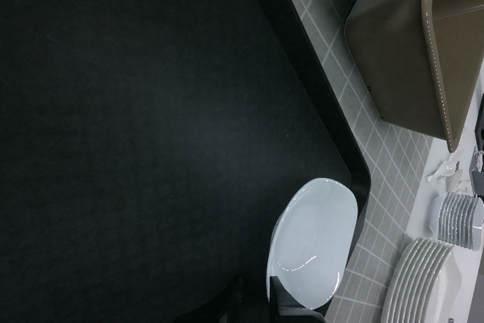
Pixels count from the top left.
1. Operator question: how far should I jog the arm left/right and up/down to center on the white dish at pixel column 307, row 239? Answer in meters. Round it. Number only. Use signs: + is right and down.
0.05, -0.01
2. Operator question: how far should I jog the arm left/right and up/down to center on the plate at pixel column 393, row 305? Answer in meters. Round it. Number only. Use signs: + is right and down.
0.23, 0.17
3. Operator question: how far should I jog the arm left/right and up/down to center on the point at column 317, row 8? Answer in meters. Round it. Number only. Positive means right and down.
0.06, -0.24
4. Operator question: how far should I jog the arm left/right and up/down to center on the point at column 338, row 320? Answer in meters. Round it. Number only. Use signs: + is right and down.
0.11, 0.14
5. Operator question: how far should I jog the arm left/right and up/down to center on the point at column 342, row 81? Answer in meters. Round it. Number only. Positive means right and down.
0.09, -0.18
